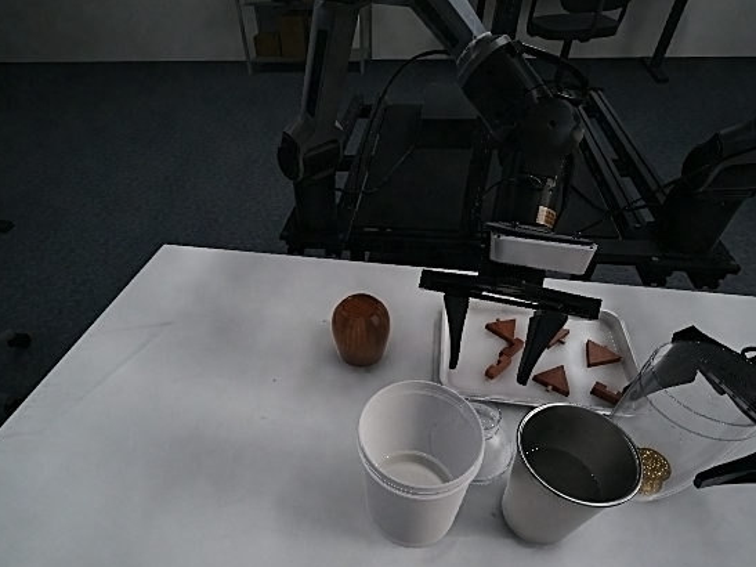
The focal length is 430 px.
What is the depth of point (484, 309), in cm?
61.7
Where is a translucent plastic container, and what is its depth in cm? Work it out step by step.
Pixel: (426, 468)
Opposite edges: (420, 380), (420, 547)
Apparent span = 547 - 380 = 167 px
True span: about 15.7 cm
Depth = focal length * true span / apparent span = 430 * 15.7 / 167 = 40.4 cm
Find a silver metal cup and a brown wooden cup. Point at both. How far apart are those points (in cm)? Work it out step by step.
Silver metal cup: pixel (582, 465), depth: about 38.4 cm
Brown wooden cup: pixel (355, 322), depth: about 51.4 cm
Offset across the image: about 23.8 cm
Depth offset = 51.4 - 38.4 = 13.0 cm
Distance = sqrt(offset across the image^2 + depth offset^2) = sqrt(23.8^2 + 13.0^2) = 27.1 cm
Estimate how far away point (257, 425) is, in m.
0.514
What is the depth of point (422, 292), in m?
0.661
